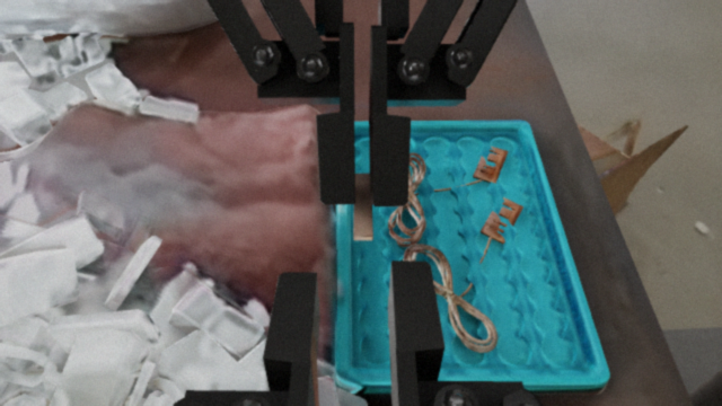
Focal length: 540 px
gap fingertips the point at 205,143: 16.5 centimetres
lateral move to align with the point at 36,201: 11.8 centimetres left
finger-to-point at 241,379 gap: 6.0 centimetres
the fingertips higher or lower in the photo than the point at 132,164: lower
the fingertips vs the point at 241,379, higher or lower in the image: higher
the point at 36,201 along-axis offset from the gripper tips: 7.8 centimetres
